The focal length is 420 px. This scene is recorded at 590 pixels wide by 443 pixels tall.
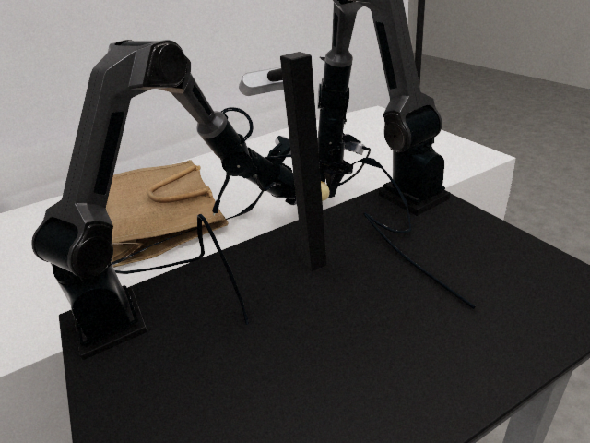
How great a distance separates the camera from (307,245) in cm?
67.8

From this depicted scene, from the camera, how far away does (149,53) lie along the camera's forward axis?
1.863 feet

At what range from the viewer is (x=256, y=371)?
1.801 feet

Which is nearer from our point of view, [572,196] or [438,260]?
[438,260]

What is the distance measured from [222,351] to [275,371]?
0.273 feet

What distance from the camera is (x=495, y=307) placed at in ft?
1.961

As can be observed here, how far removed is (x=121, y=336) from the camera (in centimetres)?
61.0

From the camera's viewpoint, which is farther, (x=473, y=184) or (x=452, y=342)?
(x=473, y=184)

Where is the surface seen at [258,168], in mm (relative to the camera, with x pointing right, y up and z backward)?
(-73, 106, -847)

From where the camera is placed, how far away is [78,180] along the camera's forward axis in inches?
21.78

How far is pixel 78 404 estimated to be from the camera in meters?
0.534

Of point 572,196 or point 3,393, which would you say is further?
point 572,196

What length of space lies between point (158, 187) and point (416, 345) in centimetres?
80.7

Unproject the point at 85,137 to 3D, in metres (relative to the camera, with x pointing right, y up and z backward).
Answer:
(-0.274, 0.109, -0.556)

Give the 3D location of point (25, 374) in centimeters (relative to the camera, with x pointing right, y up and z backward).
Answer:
(-46.9, -26.5, -73.8)

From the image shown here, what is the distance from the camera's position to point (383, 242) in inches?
29.43

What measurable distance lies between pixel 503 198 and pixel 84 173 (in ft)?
3.652

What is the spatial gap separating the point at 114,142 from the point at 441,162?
558 mm

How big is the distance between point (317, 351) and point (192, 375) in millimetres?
167

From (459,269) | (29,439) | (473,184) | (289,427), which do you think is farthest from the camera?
(473,184)

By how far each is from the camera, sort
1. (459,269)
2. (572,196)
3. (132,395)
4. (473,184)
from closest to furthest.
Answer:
(132,395) → (459,269) → (473,184) → (572,196)

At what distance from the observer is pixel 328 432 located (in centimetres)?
47.2

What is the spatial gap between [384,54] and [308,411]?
0.589m
